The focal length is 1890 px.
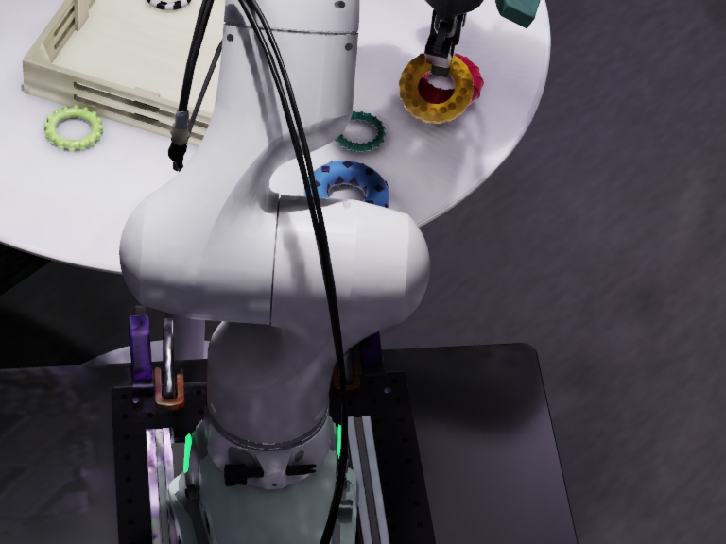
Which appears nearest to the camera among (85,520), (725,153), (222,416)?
(222,416)

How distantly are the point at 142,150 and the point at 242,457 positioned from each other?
23.33 inches

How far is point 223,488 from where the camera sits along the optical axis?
170.7cm

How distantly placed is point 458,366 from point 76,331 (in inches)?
57.96

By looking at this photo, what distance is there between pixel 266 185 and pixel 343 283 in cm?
10.1

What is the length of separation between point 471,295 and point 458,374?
1481mm

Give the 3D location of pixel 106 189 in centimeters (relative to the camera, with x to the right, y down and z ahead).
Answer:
(-28.9, -9.3, 212.5)

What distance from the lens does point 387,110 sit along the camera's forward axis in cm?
224.9

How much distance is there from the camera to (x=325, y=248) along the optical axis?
4.720 ft

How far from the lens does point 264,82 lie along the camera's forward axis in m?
1.492

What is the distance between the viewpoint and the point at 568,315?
345.3cm

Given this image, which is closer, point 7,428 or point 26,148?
point 7,428

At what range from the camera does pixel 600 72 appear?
3.898 metres

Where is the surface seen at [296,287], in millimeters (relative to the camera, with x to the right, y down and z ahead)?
(-54, 13, 1523)

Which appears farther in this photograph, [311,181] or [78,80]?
[78,80]

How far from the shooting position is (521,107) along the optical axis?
2274 millimetres

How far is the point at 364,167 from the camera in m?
2.143
